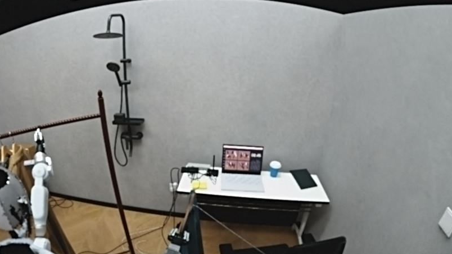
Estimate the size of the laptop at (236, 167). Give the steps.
Actual size ≈ 33.7 cm
Endpoints: (221, 167), (261, 169)
Apparent size = √((261 − 221)² + (169 − 167)²) = 40 px
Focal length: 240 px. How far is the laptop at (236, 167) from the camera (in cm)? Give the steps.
Distance from the camera = focal length × actual size ÷ apparent size = 240 × 33.7 ÷ 40 = 202.2 cm
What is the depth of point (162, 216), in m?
2.60
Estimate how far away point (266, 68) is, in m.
1.77
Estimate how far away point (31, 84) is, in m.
2.06
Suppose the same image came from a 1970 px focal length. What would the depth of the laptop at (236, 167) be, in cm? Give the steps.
Distance from the camera = focal length × actual size ÷ apparent size = 1970 × 33.7 ÷ 40 = 1659.7 cm
